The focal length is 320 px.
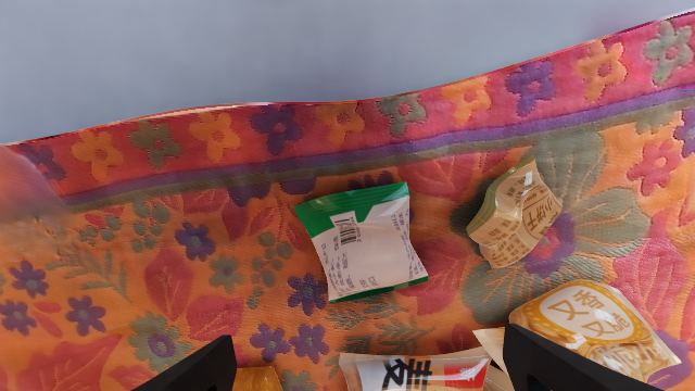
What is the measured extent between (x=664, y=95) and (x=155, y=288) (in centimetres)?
35.3

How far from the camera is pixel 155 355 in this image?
0.247 meters

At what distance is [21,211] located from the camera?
21.7cm

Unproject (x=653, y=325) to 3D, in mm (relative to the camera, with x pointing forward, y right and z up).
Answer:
(234, 222, -94)

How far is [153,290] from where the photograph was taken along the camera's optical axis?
0.234m

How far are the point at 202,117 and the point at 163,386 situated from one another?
16.2cm

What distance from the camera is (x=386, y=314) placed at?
9.24 inches

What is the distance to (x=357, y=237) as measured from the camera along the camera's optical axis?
0.195 meters

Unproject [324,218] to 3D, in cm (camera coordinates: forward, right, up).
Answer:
(18.8, -1.4, -1.4)

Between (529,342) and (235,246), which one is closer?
(529,342)

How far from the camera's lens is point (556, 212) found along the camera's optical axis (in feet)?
0.643

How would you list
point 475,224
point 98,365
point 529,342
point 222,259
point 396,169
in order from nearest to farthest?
1. point 529,342
2. point 475,224
3. point 396,169
4. point 222,259
5. point 98,365

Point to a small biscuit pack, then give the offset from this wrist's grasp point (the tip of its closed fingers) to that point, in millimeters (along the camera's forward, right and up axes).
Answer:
[520, 196], offset (70, 88, 49)

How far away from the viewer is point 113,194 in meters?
0.213

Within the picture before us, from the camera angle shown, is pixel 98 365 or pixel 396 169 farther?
pixel 98 365

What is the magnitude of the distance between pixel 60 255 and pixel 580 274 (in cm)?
36.5

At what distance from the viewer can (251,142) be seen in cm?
20.1

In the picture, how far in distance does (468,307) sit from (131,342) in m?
0.254
